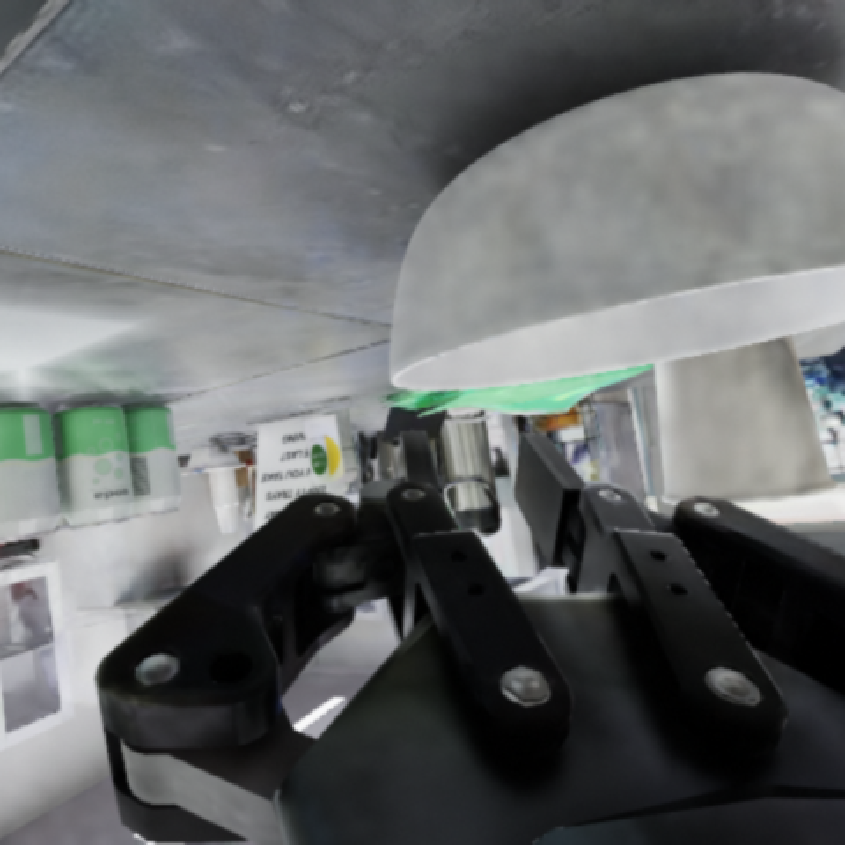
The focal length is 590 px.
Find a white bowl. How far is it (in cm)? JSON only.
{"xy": [754, 238], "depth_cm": 12.4}
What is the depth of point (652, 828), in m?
0.04
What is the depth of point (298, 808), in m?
0.06
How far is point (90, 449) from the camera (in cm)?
56.5
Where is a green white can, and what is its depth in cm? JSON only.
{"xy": [2, 477], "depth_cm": 50.8}
